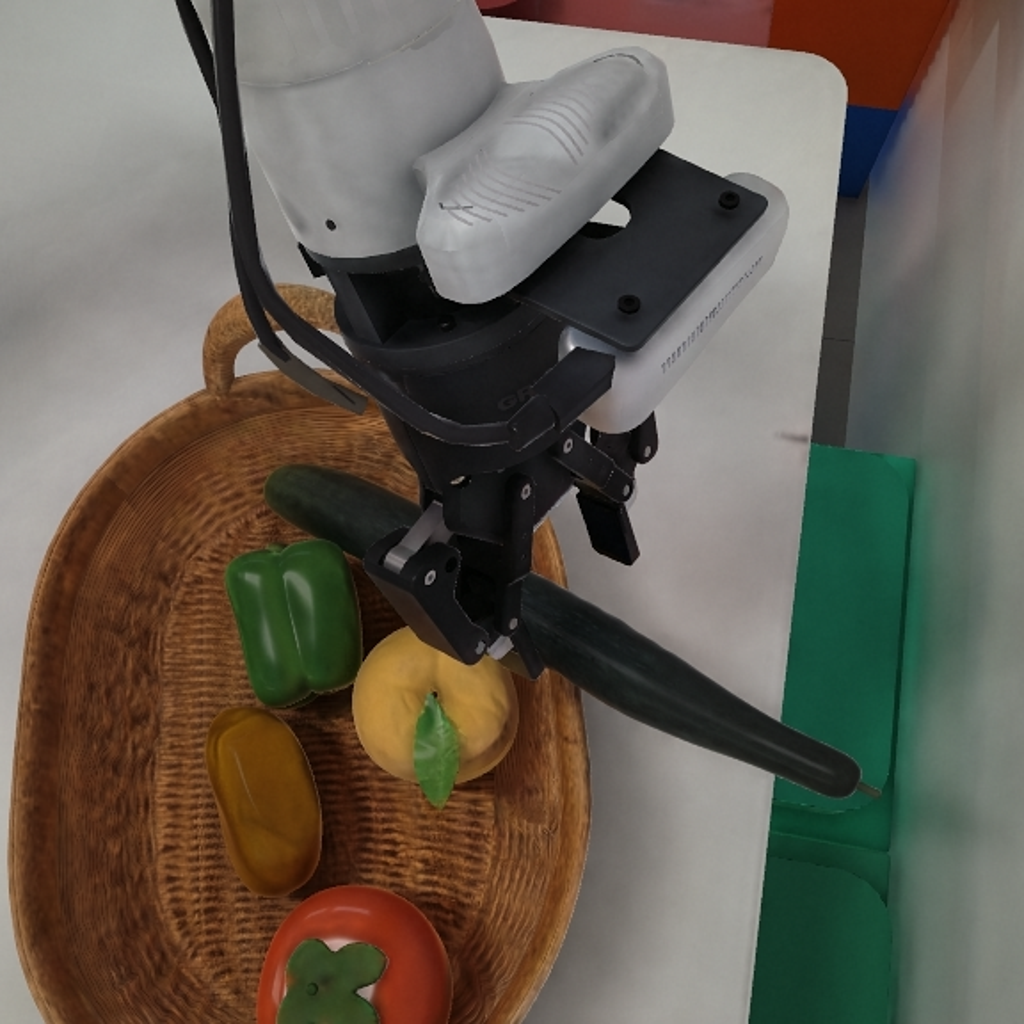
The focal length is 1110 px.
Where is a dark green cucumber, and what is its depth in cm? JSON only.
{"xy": [774, 749], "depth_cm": 45.2}
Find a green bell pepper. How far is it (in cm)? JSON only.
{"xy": [288, 628], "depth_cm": 53.6}
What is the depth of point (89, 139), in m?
0.719
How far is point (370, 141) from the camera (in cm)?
28.5
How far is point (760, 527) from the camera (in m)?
0.614
